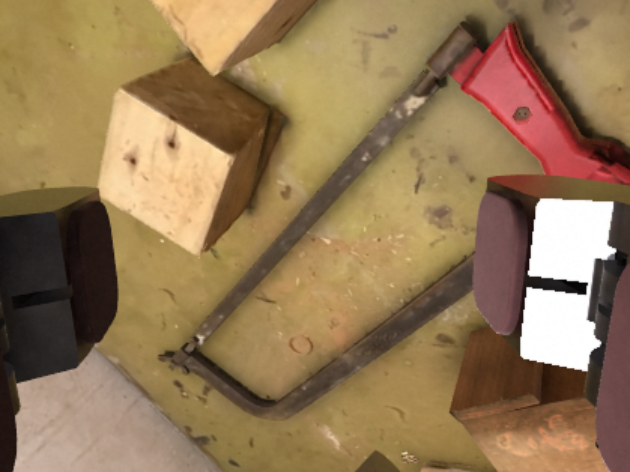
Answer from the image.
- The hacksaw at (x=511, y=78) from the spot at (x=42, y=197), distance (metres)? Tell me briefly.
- Around 0.242 m, point to point.
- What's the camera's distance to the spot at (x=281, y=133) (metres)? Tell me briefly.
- 0.386 m, roughly.
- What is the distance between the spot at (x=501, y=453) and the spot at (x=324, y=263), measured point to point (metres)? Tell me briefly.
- 0.176 m or so.
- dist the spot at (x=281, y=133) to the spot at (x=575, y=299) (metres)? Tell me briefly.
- Best guess: 0.296 m.
